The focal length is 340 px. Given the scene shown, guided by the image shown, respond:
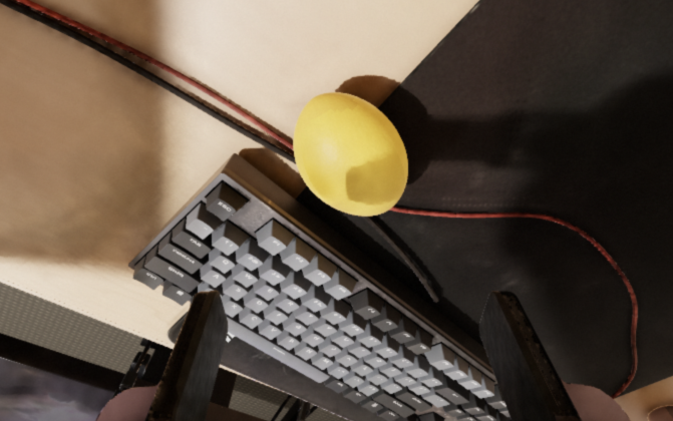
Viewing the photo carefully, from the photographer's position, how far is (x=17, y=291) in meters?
1.533

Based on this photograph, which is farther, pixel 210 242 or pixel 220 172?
pixel 210 242

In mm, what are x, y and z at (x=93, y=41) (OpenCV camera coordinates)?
(-132, -93, 176)

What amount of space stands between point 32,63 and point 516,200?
12.21 inches

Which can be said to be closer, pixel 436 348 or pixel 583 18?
pixel 583 18

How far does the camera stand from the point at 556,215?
9.45 inches

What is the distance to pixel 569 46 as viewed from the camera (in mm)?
171

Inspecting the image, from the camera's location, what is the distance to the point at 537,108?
193mm

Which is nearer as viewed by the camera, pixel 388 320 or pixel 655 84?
pixel 655 84

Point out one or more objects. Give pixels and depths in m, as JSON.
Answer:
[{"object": "keyboard", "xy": [321, 315], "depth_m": 0.260}, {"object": "red cable", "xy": [23, 0], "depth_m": 0.164}]

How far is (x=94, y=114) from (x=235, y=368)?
27.7 cm

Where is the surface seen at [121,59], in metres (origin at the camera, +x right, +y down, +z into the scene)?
(-0.119, -0.085, 0.180)

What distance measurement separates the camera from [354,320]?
26.2 centimetres

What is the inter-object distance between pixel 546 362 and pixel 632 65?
178 millimetres

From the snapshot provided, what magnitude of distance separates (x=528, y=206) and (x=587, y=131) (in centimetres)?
6.0

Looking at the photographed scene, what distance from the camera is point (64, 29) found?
17.1 centimetres

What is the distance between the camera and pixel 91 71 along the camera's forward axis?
7.44 inches

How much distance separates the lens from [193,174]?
0.759ft
